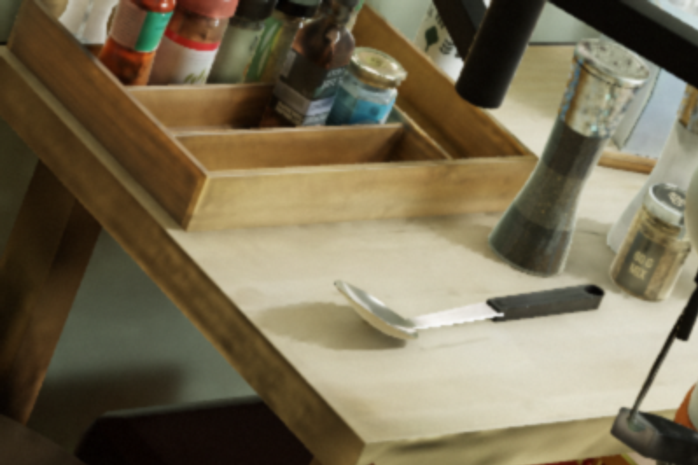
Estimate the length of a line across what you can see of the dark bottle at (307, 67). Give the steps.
Actual size ≈ 5.1 cm
Opposite edges: (286, 59), (342, 82)
Apparent size = √((342 − 286)² + (82 − 59)²) = 61 px
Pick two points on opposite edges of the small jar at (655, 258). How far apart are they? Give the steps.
Actual size ≈ 5.3 cm
Opposite edges: (623, 242), (680, 271)
Apparent size = √((680 − 623)² + (271 − 242)²) = 64 px
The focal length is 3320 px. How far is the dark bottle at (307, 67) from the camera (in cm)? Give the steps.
Distance from the camera = focal length × actual size ÷ apparent size = 3320 × 5.1 ÷ 61 = 277.6 cm
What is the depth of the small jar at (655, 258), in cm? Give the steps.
Distance from the camera = focal length × actual size ÷ apparent size = 3320 × 5.3 ÷ 64 = 274.9 cm
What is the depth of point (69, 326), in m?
2.953
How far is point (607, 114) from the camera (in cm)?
264.5
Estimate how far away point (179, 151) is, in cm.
253.7
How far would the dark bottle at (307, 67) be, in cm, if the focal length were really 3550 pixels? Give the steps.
Distance from the camera = focal length × actual size ÷ apparent size = 3550 × 5.1 ÷ 61 = 296.8 cm
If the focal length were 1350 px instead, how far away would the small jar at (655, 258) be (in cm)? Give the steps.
Distance from the camera = focal length × actual size ÷ apparent size = 1350 × 5.3 ÷ 64 = 111.8 cm
